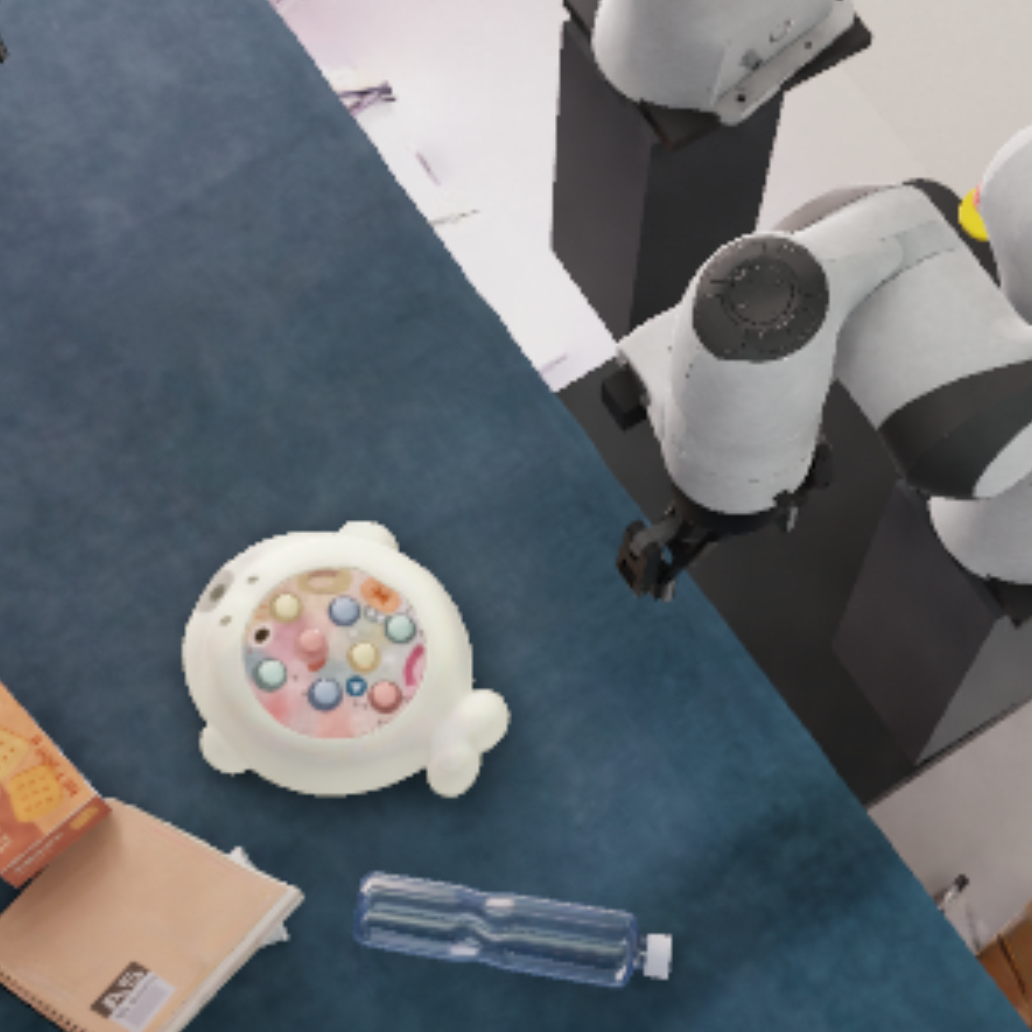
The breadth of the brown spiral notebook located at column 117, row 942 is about 0.17m.
